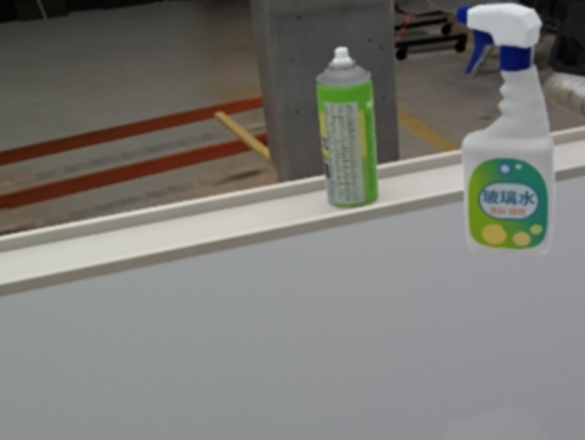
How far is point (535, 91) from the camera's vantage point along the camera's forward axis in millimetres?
685

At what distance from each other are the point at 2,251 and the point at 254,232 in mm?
300

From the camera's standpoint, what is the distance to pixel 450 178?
947mm

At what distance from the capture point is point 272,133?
1.188 m

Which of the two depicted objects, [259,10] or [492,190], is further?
[259,10]

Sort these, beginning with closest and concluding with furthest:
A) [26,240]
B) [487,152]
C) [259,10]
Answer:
[487,152]
[26,240]
[259,10]

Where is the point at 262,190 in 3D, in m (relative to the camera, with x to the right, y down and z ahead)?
(-0.037, -0.038, 0.938)

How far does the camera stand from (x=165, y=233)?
2.917 ft

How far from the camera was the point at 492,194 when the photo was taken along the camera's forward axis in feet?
2.391

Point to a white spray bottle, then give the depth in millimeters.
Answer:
(524, 196), 718 millimeters

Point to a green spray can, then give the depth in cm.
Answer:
(336, 99), 83.5 cm

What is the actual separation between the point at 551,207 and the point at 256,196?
0.375 meters

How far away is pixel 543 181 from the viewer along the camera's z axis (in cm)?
70.8

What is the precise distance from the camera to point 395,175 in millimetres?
972

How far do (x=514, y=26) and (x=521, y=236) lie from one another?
0.694 ft

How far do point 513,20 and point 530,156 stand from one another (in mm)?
130

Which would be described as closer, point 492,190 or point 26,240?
point 492,190

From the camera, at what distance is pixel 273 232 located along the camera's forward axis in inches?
33.35

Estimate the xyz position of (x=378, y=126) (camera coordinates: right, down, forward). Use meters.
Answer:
(0.134, -0.144, 1.127)
